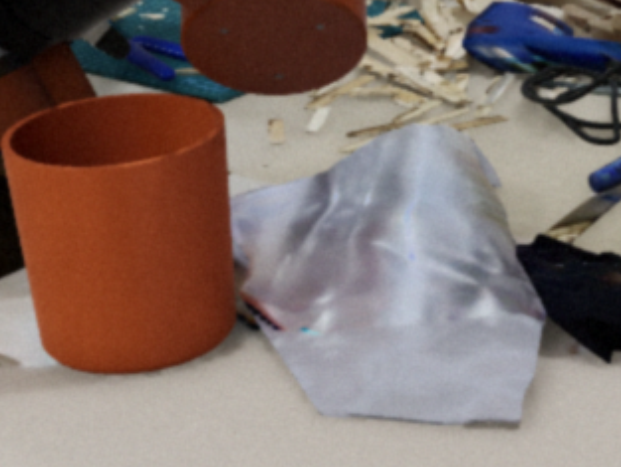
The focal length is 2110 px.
What depth would a depth sensor at the camera report for the point at (431, 155), in cm? Answer in a sentence.
=> Seen from the camera, the point at (431, 155) lies at a depth of 119.6 centimetres.
Distance of the large orange pot at (100, 195) relative to the point at (612, 90), in cm? Answer in a sentence.
=> The estimated distance from the large orange pot at (100, 195) to the point at (612, 90) is 45.1 centimetres.
What's nearer the camera in this picture, the large orange pot at (100, 195) or the point at (487, 96)? Answer in a sentence.
=> Comparing the large orange pot at (100, 195) and the point at (487, 96), the smaller distance from the camera belongs to the large orange pot at (100, 195).
Need depth of the point at (26, 132) from the camera. Use cm. Answer in a sentence.
=> In this image, the depth of the point at (26, 132) is roughly 106.5 centimetres.
